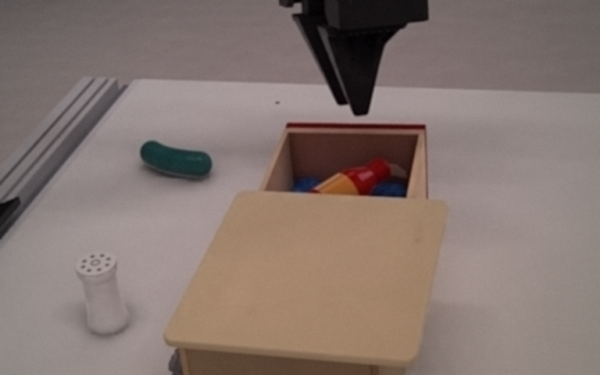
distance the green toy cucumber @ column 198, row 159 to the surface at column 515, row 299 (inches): 13
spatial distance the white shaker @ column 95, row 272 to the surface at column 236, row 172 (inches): 10
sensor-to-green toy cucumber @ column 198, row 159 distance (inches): 38
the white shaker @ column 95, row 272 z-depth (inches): 30
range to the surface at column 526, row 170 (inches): 37
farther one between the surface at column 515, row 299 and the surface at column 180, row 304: surface at column 515, row 299
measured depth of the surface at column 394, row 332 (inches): 24
